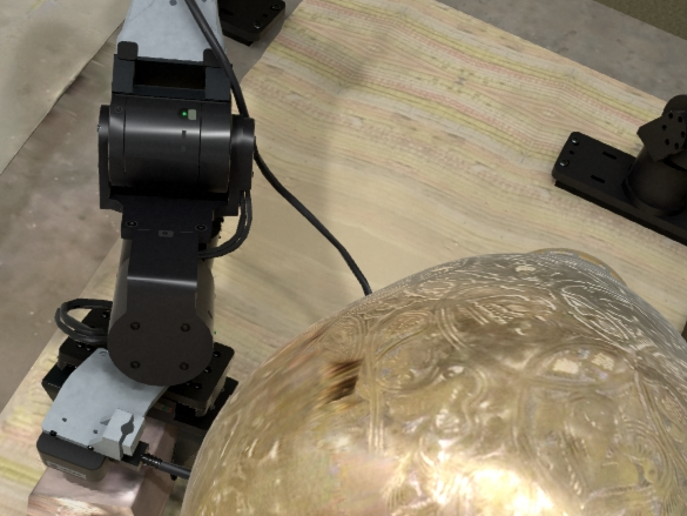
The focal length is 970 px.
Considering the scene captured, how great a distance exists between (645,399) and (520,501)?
0.08 metres

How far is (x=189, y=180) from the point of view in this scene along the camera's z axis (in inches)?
21.79

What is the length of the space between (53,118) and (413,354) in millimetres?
609

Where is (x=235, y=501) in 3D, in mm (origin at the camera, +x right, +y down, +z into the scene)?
(-49, 110, 434)

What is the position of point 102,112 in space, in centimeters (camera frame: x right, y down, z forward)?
(-13.3, -8.0, 54.8)

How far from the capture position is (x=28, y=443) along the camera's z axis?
2.339 ft

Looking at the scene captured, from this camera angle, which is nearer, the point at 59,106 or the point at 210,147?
the point at 210,147

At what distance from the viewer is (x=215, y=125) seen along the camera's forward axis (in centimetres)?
54.3

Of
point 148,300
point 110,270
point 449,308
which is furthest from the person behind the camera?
point 110,270

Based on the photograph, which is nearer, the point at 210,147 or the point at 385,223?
the point at 210,147

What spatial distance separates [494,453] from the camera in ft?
1.28

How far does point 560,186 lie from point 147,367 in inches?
22.10

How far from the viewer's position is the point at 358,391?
426 mm

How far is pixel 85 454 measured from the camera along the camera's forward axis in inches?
22.62

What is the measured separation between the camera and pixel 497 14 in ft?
3.75

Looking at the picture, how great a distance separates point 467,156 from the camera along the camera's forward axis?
38.60 inches

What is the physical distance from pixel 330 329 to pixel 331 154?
0.49m

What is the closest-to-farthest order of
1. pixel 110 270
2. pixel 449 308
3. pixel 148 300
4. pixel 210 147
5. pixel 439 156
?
1. pixel 449 308
2. pixel 148 300
3. pixel 210 147
4. pixel 110 270
5. pixel 439 156

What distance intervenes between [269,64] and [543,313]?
63.3cm

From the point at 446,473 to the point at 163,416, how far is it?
28.6 centimetres

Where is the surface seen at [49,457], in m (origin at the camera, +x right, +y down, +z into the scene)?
(-0.175, 0.119, 0.575)

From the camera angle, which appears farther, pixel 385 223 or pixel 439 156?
pixel 439 156

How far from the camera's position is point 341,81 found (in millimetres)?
1023
